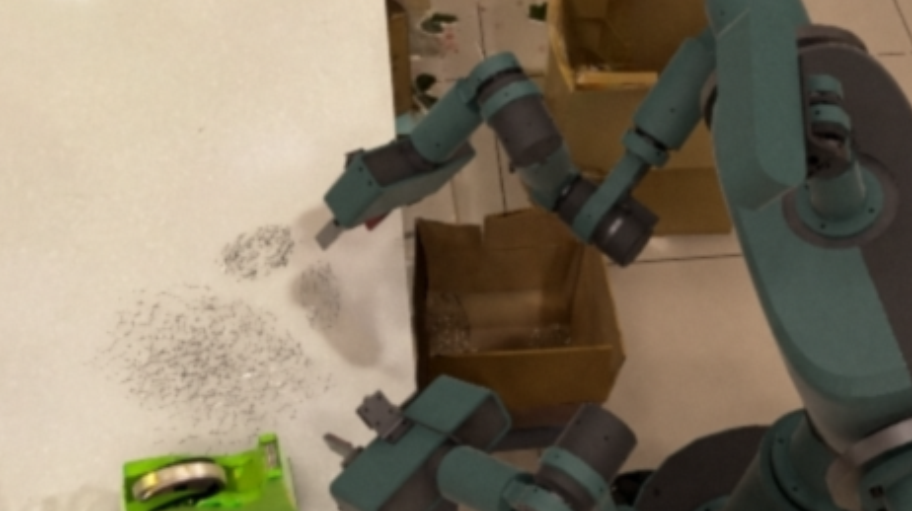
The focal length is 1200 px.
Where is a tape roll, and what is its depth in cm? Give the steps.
Pixel: (168, 480)
Endpoints: (134, 485), (224, 471)
Size in the image = sqrt((224 - 134)^2 + (485 - 471)^2) = 91 px
Real size: about 8.2 cm
Distance = focal length * real size / size in the image = 1200 * 8.2 / 91 = 108.1 cm
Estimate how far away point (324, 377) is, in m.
1.28
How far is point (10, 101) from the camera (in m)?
1.49
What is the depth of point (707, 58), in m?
1.30
